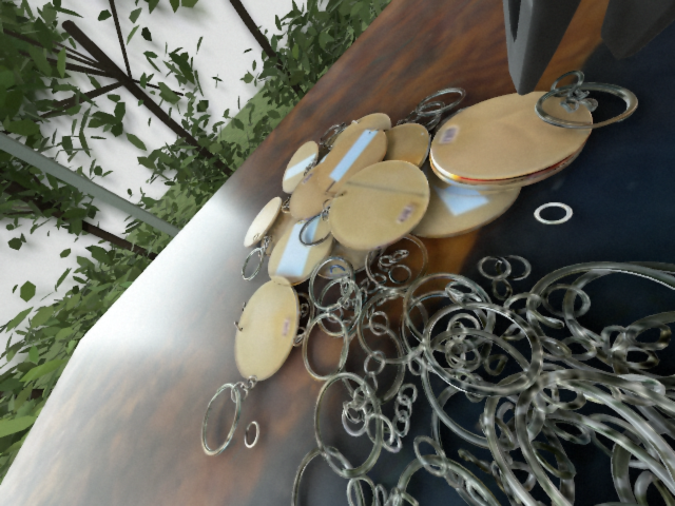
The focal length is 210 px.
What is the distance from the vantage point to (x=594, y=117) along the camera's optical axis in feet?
0.248

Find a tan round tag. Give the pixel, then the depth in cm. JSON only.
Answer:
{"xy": [479, 142], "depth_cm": 8.6}

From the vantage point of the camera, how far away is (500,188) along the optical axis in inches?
3.00

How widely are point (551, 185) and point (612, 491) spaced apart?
8.0 centimetres

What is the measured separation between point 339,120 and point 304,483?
10.18 inches

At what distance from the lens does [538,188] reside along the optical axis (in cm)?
7.4

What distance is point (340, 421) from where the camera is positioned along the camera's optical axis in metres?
0.071

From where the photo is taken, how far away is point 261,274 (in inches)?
5.82

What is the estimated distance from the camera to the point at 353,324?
82mm

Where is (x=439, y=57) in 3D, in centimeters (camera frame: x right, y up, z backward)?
(8.0, 15.4, -16.4)

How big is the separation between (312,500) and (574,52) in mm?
207

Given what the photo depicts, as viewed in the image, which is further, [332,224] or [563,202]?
[332,224]

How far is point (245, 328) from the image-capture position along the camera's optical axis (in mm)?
119

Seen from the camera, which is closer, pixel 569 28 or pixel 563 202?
pixel 563 202

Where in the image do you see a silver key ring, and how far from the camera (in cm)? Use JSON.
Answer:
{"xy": [542, 115], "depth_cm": 7.5}

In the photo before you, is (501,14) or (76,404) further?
(76,404)

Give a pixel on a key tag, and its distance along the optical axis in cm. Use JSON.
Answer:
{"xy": [275, 316], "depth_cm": 10.7}

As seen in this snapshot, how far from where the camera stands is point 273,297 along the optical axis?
115 mm

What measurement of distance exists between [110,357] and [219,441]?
0.253 metres

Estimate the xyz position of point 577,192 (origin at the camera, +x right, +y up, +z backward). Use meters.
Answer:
(0.077, 0.020, -0.067)
